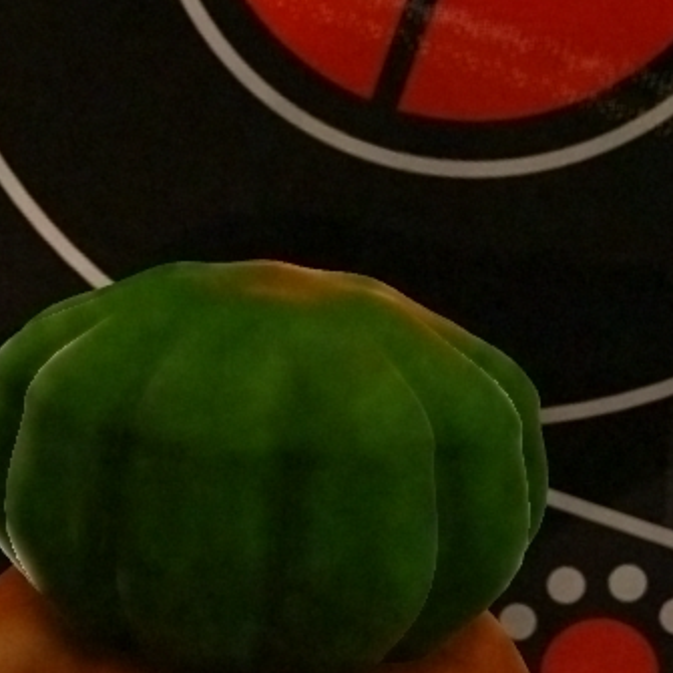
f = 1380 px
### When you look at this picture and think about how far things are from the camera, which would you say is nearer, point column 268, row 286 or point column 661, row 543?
Looks like point column 268, row 286.

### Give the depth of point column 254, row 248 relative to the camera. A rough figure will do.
Roughly 5 in.

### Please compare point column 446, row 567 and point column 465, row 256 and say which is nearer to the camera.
Point column 446, row 567 is closer.

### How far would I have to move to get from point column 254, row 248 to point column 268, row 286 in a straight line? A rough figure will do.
Around 2 in, point to point.

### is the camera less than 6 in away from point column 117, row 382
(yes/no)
Yes.

